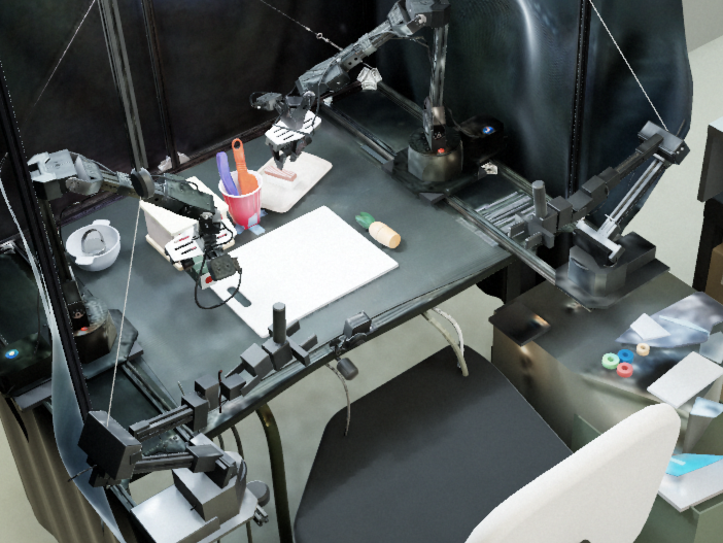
[request] Estimate the camera's range to the orange-red utensil at (246, 183). [feet] A rough figure will do.
[reply] 10
[request] Pixel (318, 169) nearer to the lens than pixel (366, 498)?
[reply] no
[request] What is the distance between the camera and pixel (11, 227) in feet? A rough figure will do.
[reply] 10
